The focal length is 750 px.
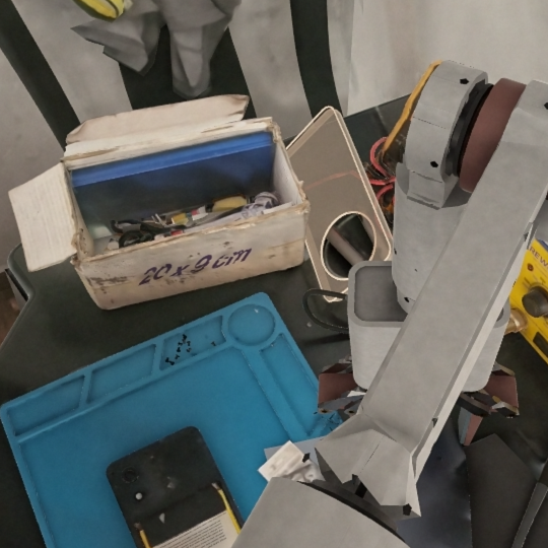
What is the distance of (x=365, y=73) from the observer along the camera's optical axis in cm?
143.9

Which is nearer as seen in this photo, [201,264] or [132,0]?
[201,264]

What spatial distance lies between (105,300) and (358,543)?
478 mm

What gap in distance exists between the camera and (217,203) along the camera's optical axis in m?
0.692

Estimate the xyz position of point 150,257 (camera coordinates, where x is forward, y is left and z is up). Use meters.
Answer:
(0.605, 0.098, 0.013)

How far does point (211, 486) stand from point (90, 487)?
9.2 cm

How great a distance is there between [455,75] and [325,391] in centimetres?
27.7

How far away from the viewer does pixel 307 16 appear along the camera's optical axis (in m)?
1.029

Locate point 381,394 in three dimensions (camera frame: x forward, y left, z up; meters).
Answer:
(0.230, -0.033, -0.037)

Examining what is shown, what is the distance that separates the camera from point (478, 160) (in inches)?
10.99

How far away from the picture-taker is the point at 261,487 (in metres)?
0.564

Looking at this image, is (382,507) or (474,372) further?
(474,372)

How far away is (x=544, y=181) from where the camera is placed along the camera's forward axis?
0.851ft

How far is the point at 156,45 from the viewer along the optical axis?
0.997 meters

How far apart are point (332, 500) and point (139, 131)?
55.1 cm

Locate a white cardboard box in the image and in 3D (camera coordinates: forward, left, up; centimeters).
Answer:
(219, 261), at (63.8, 4.6, 1.1)

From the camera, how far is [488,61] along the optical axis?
1035 mm

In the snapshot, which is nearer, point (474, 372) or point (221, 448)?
point (474, 372)
